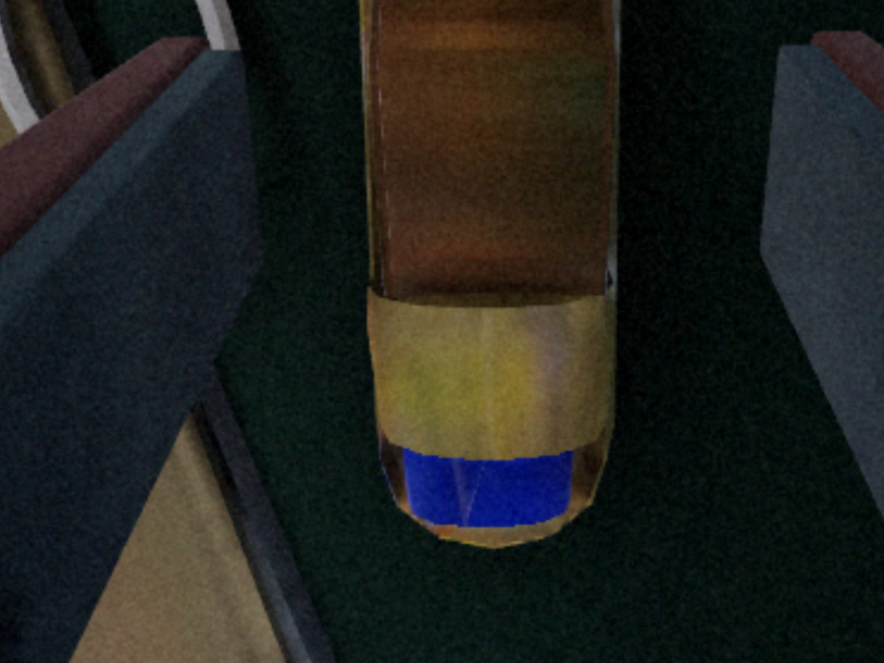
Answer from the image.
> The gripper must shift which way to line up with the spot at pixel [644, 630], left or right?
Right
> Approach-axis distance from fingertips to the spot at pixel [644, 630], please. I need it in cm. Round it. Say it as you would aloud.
Two centimetres
